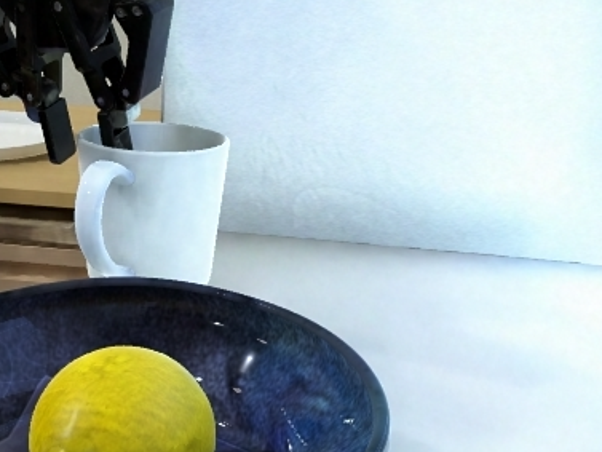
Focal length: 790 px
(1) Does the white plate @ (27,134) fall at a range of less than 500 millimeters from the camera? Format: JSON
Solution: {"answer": false}
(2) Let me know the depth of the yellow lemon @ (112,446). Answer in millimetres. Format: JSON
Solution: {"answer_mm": 236}
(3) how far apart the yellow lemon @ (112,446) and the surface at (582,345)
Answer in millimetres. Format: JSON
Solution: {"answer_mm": 339}
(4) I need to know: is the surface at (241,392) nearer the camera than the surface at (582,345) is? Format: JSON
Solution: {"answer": true}
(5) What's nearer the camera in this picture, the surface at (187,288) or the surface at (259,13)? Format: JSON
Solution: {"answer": "surface at (187,288)"}
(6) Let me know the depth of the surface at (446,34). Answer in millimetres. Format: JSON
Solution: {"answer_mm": 591}
